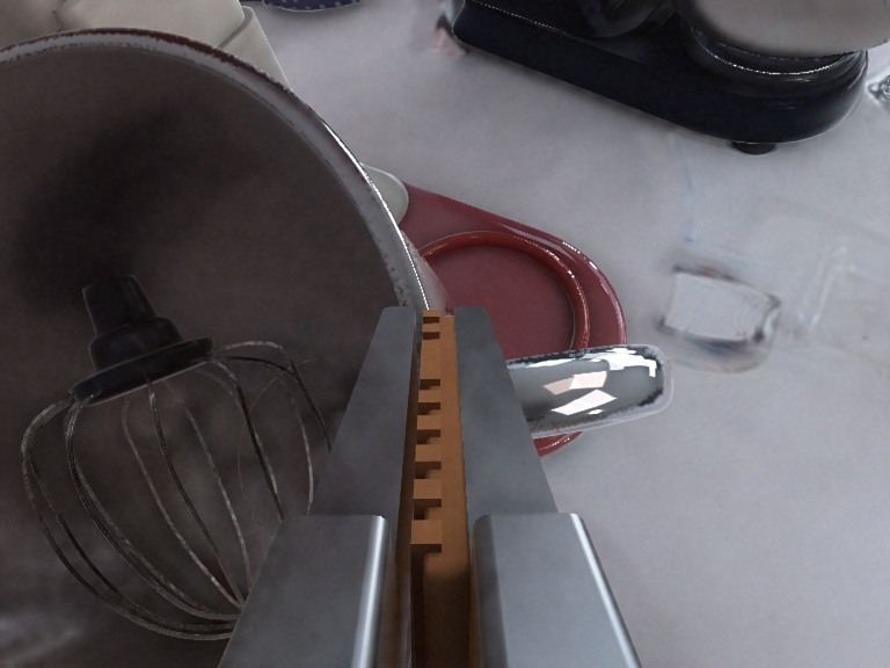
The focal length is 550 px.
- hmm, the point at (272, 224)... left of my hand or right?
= left
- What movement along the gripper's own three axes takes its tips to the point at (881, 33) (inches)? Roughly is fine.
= right 9, up 2, forward 10
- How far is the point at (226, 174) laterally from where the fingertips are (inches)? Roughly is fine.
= left 3
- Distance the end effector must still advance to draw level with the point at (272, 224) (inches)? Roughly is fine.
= 7
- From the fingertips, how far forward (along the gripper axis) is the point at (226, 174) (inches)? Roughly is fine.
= 6
